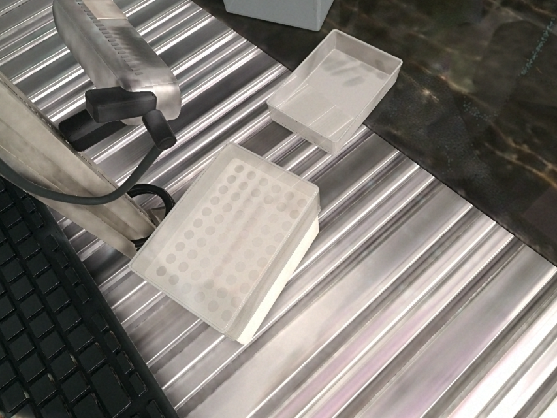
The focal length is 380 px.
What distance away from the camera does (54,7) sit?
19.3 cm

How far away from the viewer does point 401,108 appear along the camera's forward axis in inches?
14.71

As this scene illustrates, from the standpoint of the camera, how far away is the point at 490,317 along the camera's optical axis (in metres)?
0.289

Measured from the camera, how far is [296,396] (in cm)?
27.9

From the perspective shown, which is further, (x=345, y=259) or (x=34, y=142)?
(x=345, y=259)

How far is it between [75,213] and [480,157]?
0.330 metres

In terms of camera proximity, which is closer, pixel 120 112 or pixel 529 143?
pixel 120 112

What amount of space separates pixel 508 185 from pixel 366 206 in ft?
0.413

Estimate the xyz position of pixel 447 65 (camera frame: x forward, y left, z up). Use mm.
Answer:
(391, -175, 148)

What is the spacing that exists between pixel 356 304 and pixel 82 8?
10.28 inches

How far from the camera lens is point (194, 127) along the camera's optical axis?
1.277 feet

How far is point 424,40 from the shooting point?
407 millimetres

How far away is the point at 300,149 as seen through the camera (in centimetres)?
36.6

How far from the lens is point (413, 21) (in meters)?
0.420

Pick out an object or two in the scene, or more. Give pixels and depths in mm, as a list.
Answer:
- white pipette tip box (217, 274): 238 mm
- translucent lid (362, 75): 393 mm

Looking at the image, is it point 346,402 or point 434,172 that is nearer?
point 346,402

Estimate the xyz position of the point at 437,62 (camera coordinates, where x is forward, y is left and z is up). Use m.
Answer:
(0.393, -0.166, 0.153)

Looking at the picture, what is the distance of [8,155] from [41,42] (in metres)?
0.376
